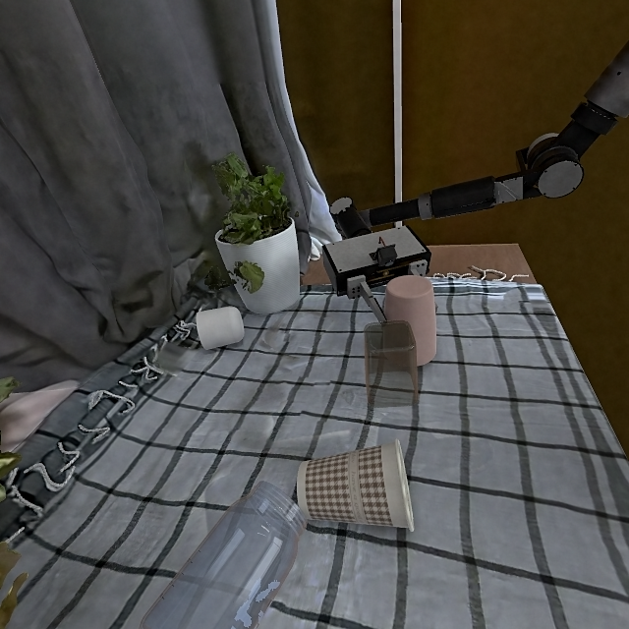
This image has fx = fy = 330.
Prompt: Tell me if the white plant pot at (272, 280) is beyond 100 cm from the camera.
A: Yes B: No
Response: B

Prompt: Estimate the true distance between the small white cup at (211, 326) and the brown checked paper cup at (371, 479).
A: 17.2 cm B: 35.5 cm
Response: B

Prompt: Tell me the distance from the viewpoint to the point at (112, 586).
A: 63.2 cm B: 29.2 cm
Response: B

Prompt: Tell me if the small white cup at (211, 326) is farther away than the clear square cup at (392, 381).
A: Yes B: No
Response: A

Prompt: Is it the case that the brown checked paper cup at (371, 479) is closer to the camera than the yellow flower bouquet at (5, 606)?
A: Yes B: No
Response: B

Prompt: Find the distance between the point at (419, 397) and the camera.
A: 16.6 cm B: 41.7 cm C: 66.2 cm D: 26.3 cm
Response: B

